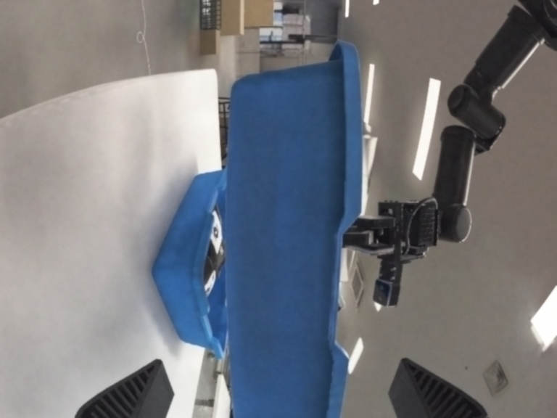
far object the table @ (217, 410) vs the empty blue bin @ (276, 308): table
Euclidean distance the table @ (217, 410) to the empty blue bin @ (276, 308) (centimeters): 110.7
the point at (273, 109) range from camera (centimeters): 16.8
